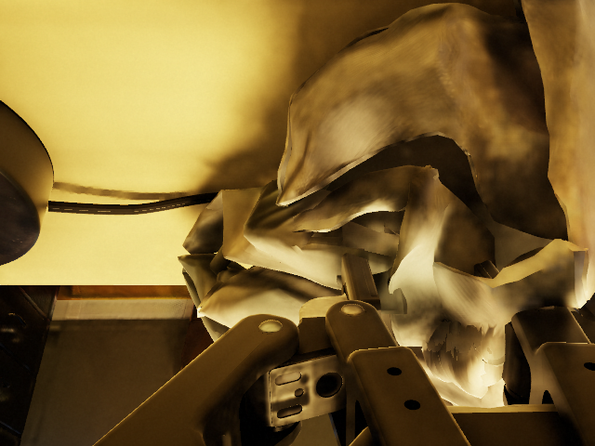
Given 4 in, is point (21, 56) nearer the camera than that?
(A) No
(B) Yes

A

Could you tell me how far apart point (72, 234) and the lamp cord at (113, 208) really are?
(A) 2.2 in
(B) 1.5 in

A

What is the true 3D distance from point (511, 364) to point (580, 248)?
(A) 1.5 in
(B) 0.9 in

A

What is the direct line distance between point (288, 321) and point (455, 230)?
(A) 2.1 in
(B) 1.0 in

A

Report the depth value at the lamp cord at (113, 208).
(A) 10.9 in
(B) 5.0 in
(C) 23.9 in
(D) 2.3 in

A

